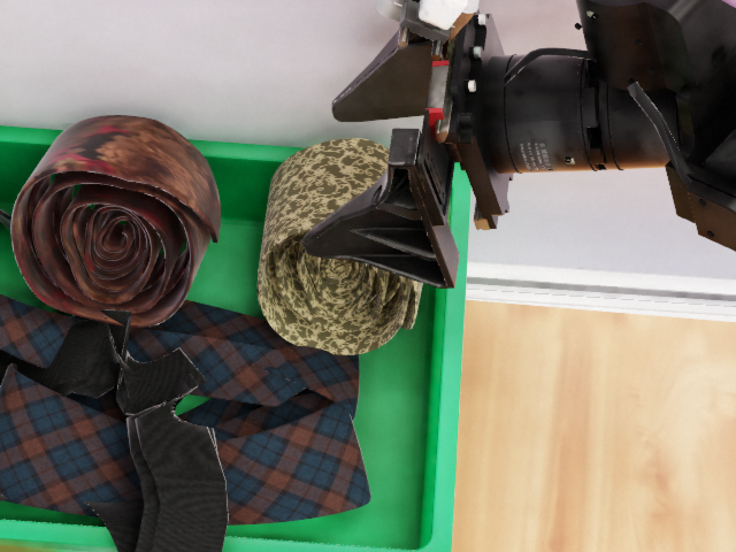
Q1. open gripper how much for the dark brown rolled tie at pixel (70, 255) (meters)?
A1. 0.10m

Q2. camera to the dark brown rolled tie at pixel (70, 255) distance pls
I need it in meters.
A2. 1.34m, roughly.

